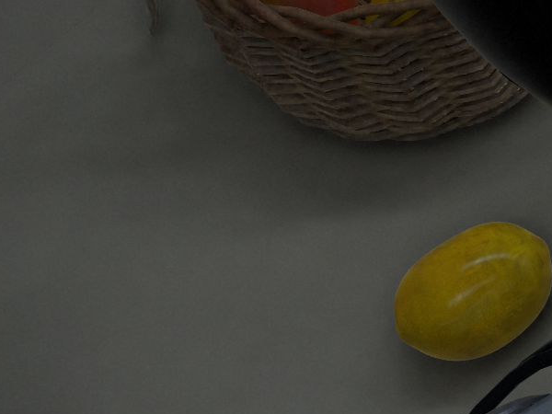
Is the width of the yellow fruit seen at (464,282) above 0.37 feet? Answer yes or no.
no

